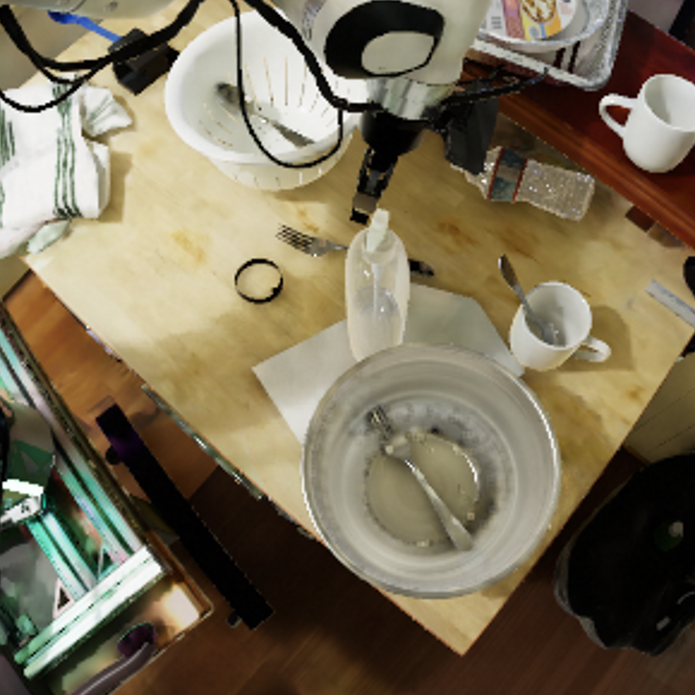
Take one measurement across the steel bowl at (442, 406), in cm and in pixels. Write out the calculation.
True span ≈ 25.7 cm
Edge pixels: (300, 470), (560, 470)
Span in pixels = 560 − 300 = 260 px
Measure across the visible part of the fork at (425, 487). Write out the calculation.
True span ≈ 19.2 cm
Edge pixels: (372, 410), (469, 551)
Span in pixels = √((469 − 372)² + (551 − 410)²) = 171 px
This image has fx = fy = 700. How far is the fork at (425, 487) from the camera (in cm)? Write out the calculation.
Depth = focal length × true span ÷ span in pixels = 700 × 19.2 ÷ 171 = 78.6 cm
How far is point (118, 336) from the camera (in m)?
0.843
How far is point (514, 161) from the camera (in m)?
0.896
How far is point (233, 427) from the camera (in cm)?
81.2
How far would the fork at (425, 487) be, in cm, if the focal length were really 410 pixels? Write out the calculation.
Depth = focal length × true span ÷ span in pixels = 410 × 19.2 ÷ 171 = 46.0 cm
